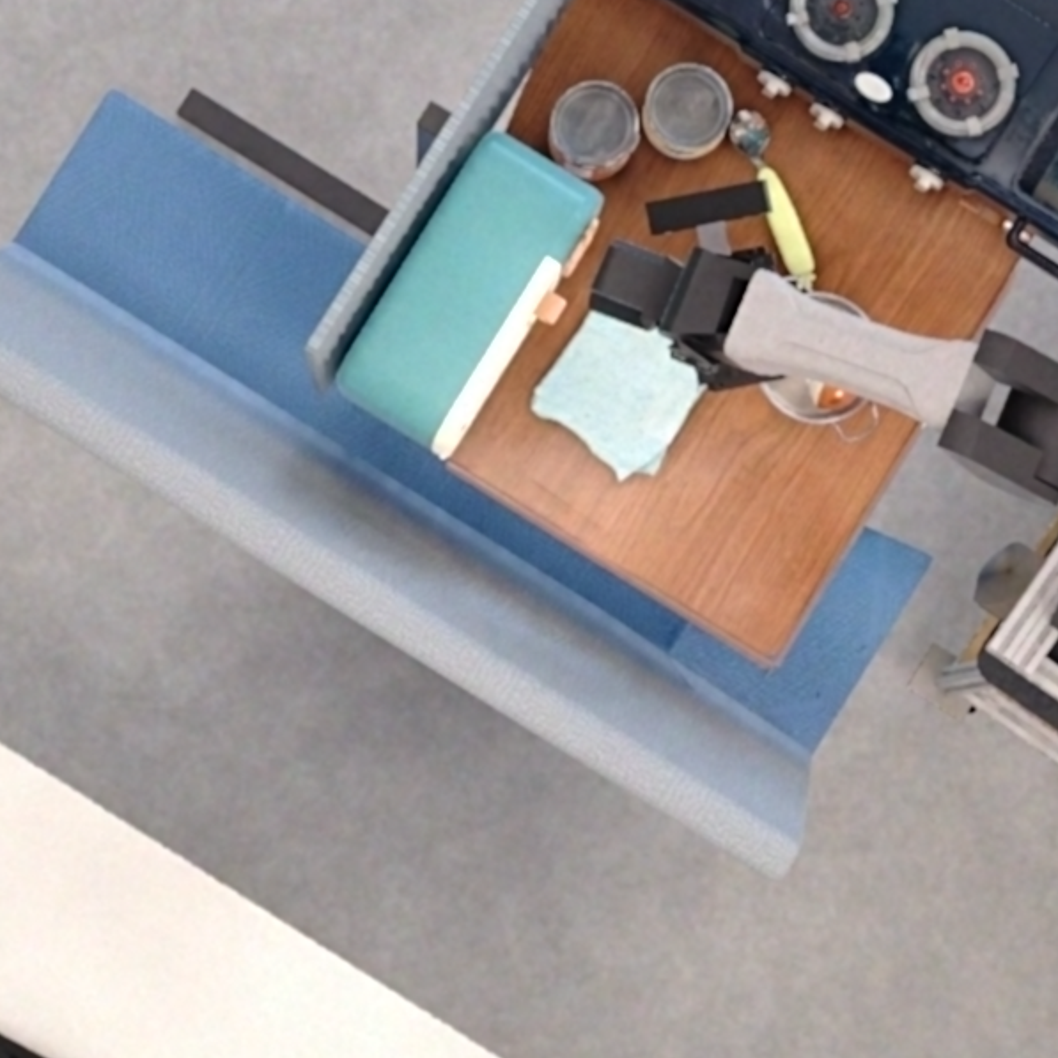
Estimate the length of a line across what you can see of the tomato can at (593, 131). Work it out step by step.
Physical size ≈ 6.8 cm
Endpoints: (549, 131), (637, 131)
Size in the image = 637 - 549 = 88 px
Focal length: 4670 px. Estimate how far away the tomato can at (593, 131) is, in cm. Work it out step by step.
Distance from the camera = focal length * physical size / size in the image = 4670 * 6.8 / 88 = 360.9 cm
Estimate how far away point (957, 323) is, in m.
3.644
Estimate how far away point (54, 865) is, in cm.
357.4
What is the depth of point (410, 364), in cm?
348.0
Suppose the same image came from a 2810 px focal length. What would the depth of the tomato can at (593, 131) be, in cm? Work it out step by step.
Distance from the camera = focal length * physical size / size in the image = 2810 * 6.8 / 88 = 217.1 cm
